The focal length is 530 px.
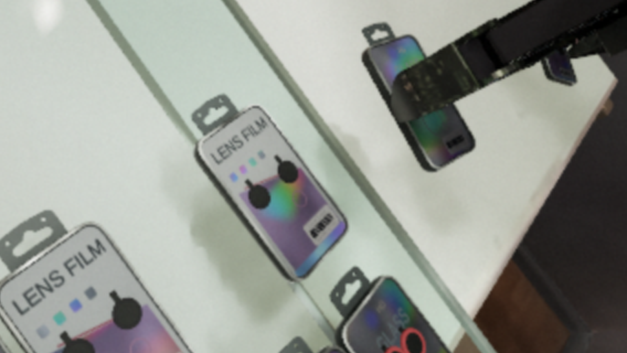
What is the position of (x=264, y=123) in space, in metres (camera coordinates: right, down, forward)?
(-0.030, -0.031, 0.302)

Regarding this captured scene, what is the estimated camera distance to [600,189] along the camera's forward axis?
1689mm

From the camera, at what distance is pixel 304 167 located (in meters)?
0.310

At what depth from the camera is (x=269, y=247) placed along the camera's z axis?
0.278 m

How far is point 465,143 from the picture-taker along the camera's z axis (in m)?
0.386

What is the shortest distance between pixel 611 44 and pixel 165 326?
9.10 inches

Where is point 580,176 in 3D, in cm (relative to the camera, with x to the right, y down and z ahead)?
(73.2, -0.9, 169.7)

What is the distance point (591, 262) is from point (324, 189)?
5.749 feet

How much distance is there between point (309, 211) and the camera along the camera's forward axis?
0.303 m

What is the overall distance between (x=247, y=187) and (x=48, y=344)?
124 millimetres

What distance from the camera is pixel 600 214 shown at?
173.6 centimetres

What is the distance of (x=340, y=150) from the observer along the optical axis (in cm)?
34.3

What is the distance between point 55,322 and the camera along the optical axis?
8.08 inches

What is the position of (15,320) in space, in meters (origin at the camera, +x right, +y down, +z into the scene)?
(-0.118, 0.058, 0.196)

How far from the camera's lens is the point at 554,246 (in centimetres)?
188.1

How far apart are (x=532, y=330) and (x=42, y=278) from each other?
6.363 feet

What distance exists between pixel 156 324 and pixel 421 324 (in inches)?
6.29
